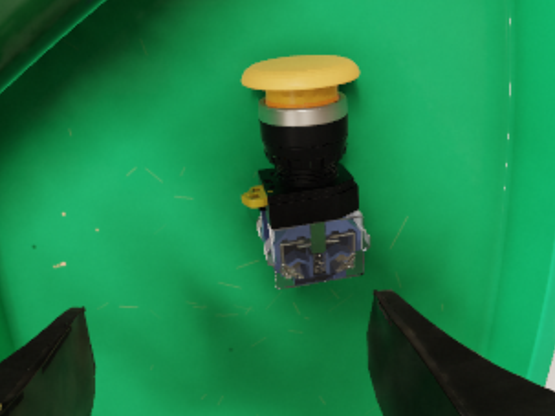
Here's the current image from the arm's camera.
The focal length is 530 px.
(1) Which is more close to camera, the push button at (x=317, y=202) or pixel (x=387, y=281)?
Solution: That would be the push button at (x=317, y=202).
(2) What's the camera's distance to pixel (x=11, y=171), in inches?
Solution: 6.9 inches, roughly.
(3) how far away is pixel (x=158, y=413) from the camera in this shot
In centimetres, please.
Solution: About 22.2 centimetres from the camera.
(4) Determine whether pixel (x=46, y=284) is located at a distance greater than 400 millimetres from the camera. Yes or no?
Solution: no
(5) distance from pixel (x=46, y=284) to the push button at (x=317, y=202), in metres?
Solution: My estimate is 0.112 metres.
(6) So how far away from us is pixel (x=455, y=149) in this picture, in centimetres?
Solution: Estimated at 20.1 centimetres.
